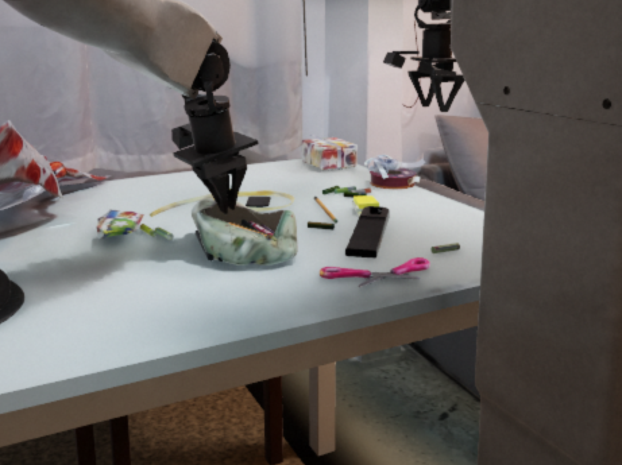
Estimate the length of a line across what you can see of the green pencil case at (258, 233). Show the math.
Actual span: about 13.6 cm
Edge pixels: (198, 230), (296, 236)
Apparent span = sqrt((296 - 198)^2 + (236 - 230)^2) = 98 px
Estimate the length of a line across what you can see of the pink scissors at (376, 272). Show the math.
Actual span: about 14.4 cm
Edge pixels: (323, 278), (428, 268)
Apparent span = sqrt((428 - 323)^2 + (278 - 268)^2) = 105 px
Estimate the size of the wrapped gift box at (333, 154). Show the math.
Actual span: about 12.9 cm
Edge pixels: (302, 149), (357, 158)
Apparent span = sqrt((357 - 302)^2 + (158 - 149)^2) = 56 px
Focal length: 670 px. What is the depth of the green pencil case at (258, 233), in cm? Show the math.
Depth = focal length * actual span / apparent span = 670 * 13.6 / 98 = 93.0 cm
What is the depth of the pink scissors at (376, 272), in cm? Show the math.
Depth = focal length * actual span / apparent span = 670 * 14.4 / 105 = 91.9 cm
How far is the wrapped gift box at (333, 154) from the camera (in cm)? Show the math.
Depth = focal length * actual span / apparent span = 670 * 12.9 / 56 = 154.3 cm
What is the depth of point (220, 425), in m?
1.82
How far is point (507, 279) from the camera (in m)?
0.63
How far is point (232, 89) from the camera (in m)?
1.89
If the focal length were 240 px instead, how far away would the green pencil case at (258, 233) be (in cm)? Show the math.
Depth = focal length * actual span / apparent span = 240 * 13.6 / 98 = 33.3 cm
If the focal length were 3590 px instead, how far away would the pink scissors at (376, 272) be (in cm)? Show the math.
Depth = focal length * actual span / apparent span = 3590 * 14.4 / 105 = 492.3 cm
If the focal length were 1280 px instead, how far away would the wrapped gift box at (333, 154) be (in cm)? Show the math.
Depth = focal length * actual span / apparent span = 1280 * 12.9 / 56 = 294.9 cm
